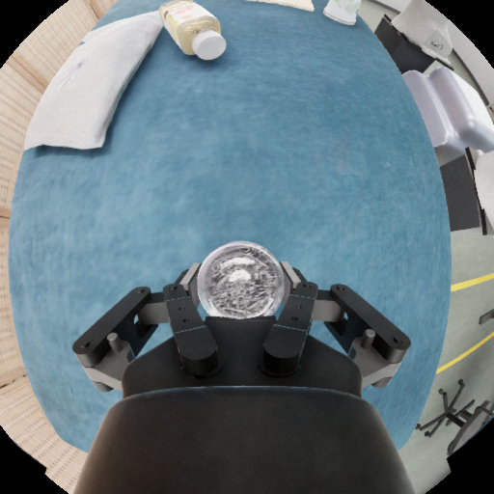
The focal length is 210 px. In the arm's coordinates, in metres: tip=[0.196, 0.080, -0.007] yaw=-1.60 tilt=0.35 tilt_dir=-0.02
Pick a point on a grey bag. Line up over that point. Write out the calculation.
Grey bag: pixel (58, 119)
Where the gripper would land: (241, 273)
Offset right in the image ≈ -0.251 m
Offset up in the image ≈ 0.199 m
Image right, in the arm's axes = (cos(yaw), sin(yaw)) = (cos(-1.60), sin(-1.60)) = (-0.029, -1.000)
Image up, in the arm's axes = (-sin(yaw), cos(yaw)) = (1.000, -0.029)
Move = offset right × image right + offset up × image up = -0.251 × (-0.029, -1.000) + 0.199 × (1.000, -0.029) = (0.206, 0.245) m
Target = tip + move = (0.196, 0.080) + (0.206, 0.245) = (0.402, 0.325) m
Length of the move = √(0.206² + 0.245²) = 0.320 m
Lined up to begin with (within 0.02 m)? 0.320 ≥ 0.02, so no
